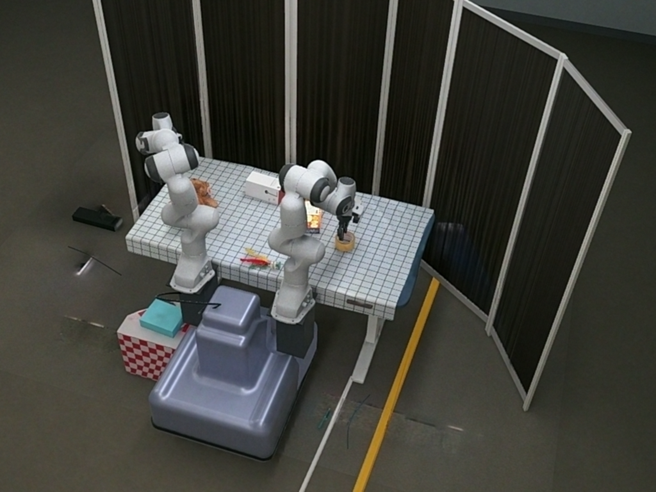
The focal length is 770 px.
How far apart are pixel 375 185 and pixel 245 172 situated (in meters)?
1.062

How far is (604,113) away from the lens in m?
2.887

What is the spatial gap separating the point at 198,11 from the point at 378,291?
1.754 m

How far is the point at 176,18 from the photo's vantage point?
3.980 meters

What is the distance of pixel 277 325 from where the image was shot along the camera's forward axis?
3562mm

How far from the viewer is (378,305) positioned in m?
3.518

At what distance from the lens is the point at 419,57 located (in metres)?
3.973

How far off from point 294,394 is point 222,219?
940 mm

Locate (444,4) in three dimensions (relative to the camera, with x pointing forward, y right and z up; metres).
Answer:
(3.611, 0.550, 1.137)

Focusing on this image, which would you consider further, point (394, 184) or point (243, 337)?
point (394, 184)

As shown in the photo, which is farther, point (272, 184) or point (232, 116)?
point (232, 116)

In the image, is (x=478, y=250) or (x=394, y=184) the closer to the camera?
(x=478, y=250)

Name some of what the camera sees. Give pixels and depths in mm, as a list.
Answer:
- teal box (163,312): 3867 mm
- black rectangular block (87,216): 4859 mm

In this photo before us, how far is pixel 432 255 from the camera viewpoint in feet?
14.792

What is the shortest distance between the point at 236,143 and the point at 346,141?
0.656 metres

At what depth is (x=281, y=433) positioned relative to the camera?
11.900ft

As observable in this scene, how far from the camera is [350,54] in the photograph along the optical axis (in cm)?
415.9

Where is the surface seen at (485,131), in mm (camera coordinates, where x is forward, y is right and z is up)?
(3713, 760, 553)
